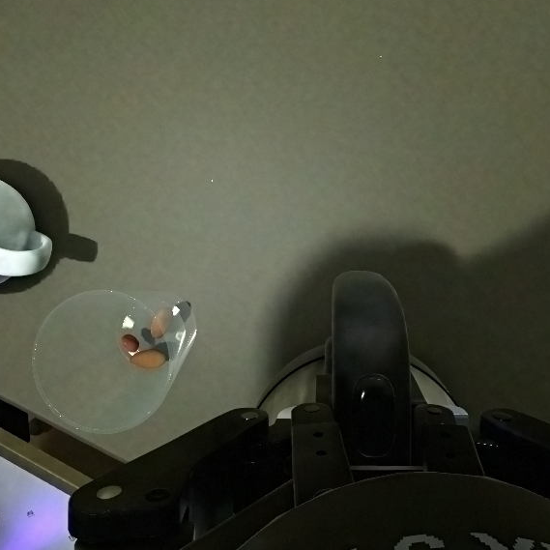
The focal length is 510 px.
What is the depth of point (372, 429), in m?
0.148
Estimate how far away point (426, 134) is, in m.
0.341
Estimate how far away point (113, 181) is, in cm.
35.0
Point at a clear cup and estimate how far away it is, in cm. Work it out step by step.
Pixel: (65, 380)
Opposite edges: (32, 361), (183, 361)
Span in the image = 183 - 32 = 151 px
True span ≈ 7.7 cm
Distance from the camera = focal length · true span / span in the image = 510 · 7.7 / 151 = 26.0 cm
